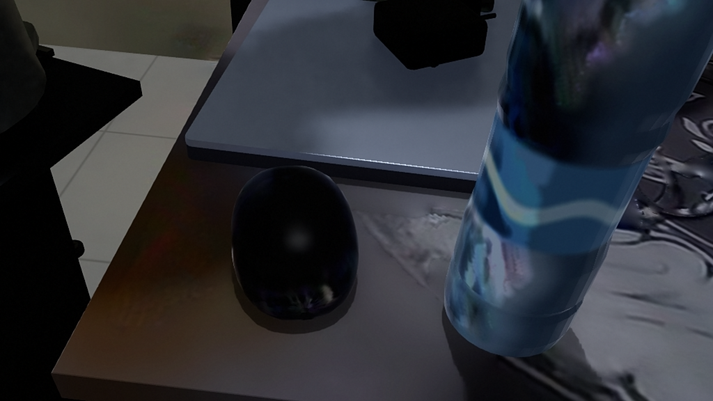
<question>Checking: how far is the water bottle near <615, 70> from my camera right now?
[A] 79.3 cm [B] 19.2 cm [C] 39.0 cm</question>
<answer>B</answer>
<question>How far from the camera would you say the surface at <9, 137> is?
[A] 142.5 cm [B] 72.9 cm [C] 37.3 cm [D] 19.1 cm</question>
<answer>C</answer>
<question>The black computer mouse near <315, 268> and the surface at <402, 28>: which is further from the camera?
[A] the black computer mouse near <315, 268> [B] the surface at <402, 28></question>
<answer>B</answer>
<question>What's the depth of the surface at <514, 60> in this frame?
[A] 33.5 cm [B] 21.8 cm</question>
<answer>B</answer>
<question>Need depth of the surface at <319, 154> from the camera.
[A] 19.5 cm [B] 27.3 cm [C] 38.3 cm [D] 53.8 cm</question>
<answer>C</answer>
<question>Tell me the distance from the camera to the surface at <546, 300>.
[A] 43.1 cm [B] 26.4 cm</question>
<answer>B</answer>
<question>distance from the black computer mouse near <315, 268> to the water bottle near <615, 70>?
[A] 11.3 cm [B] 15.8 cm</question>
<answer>B</answer>
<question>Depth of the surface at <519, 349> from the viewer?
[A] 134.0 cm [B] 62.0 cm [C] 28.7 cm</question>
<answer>C</answer>
